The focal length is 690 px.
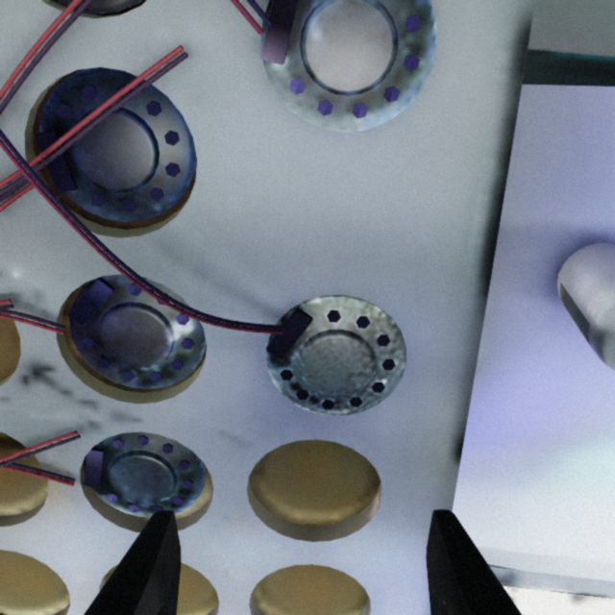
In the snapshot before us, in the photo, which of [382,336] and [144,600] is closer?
[144,600]

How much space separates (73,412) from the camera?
160 millimetres

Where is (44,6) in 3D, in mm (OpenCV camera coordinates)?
(-46, -52, 119)

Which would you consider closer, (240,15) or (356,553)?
(240,15)

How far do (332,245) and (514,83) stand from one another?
4.5 centimetres

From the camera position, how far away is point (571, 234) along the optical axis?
0.804ft

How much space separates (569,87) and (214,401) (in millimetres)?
154

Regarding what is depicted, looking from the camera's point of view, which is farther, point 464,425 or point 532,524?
point 532,524

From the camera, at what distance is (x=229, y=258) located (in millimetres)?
140

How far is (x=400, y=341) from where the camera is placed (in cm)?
14.6

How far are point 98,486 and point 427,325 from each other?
0.299ft

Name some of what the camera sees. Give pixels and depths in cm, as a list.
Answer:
- grey round speaker (339,332): 14.3 cm

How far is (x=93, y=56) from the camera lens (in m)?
0.123

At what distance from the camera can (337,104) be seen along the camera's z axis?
12.2 cm

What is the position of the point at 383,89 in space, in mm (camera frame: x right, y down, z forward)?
(13, -38, 121)

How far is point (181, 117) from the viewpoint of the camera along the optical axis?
0.130 metres

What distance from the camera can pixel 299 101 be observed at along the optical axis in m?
0.123

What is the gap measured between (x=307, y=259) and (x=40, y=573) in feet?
0.405
